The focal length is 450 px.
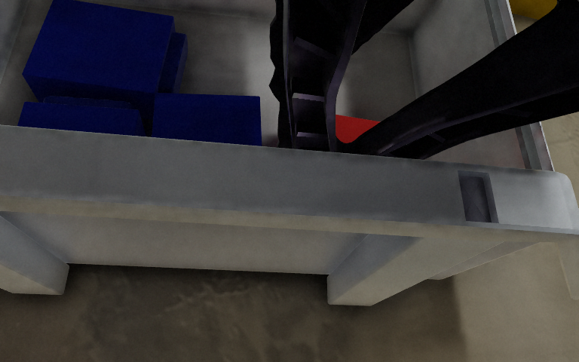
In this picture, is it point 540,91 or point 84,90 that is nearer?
point 540,91

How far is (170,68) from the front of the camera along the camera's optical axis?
0.476 feet

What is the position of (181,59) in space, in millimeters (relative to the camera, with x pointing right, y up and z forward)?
(-36, 40, 150)

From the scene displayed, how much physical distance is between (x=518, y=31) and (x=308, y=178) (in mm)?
179

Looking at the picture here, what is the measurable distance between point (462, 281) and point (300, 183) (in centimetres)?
10.3

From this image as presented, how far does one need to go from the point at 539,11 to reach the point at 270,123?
0.137 m

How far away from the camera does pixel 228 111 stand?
0.138 m

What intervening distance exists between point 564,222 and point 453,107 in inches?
1.02

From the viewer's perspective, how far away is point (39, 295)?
0.126 meters

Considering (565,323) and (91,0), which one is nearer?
(565,323)

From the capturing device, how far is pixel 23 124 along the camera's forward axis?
0.416ft

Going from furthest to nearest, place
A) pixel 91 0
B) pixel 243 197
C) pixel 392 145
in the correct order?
pixel 91 0 → pixel 392 145 → pixel 243 197

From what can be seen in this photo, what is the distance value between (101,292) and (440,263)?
94 millimetres

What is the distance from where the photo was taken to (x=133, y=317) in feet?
0.416

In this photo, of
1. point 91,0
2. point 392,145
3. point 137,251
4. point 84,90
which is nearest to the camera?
point 392,145

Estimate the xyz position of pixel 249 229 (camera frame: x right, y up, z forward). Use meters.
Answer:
(-0.009, -0.011, 0.099)

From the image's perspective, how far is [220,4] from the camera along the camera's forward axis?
0.564 feet

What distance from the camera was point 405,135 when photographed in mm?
86

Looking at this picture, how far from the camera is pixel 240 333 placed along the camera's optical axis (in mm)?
129

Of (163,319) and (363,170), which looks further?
(163,319)

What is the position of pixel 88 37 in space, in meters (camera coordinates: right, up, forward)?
(-0.063, 0.045, 0.142)

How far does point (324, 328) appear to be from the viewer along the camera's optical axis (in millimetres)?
133

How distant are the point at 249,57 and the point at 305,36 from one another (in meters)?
0.107
